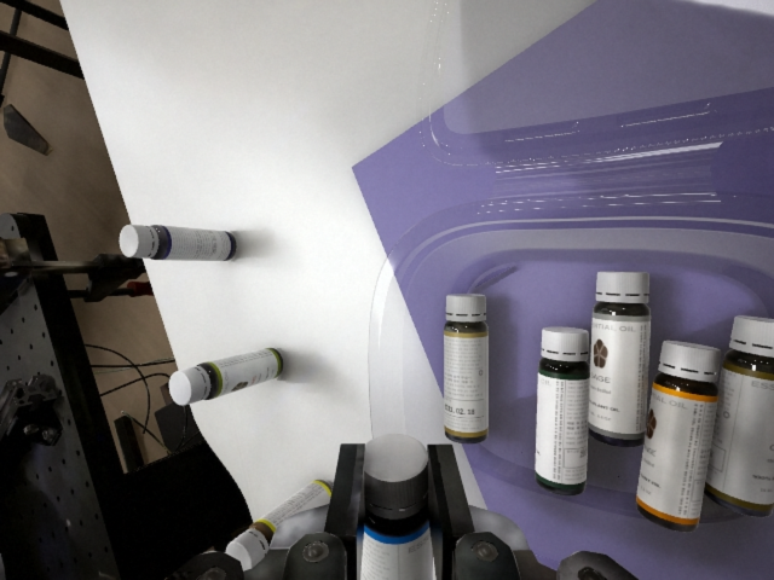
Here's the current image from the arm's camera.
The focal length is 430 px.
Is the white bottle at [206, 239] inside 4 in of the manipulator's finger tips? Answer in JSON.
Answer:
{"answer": false}
